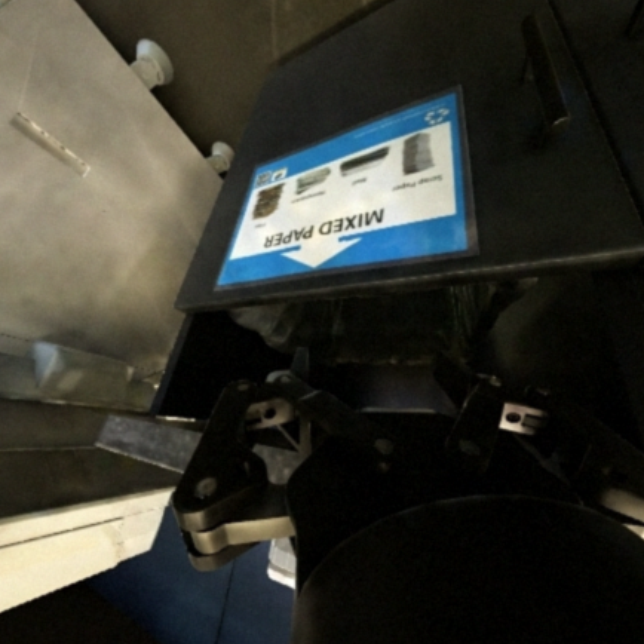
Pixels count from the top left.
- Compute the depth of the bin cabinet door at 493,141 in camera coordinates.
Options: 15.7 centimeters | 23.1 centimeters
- 23.1 centimeters
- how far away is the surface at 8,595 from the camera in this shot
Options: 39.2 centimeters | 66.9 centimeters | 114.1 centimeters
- 39.2 centimeters
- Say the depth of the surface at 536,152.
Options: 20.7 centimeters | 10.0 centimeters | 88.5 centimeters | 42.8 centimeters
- 20.7 centimeters
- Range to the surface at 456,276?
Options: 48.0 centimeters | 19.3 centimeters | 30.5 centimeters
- 19.3 centimeters
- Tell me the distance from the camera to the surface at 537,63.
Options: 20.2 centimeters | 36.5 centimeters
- 20.2 centimeters
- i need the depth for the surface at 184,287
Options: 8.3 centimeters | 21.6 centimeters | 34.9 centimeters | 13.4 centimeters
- 34.9 centimeters
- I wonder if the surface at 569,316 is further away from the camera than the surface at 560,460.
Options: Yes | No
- Yes
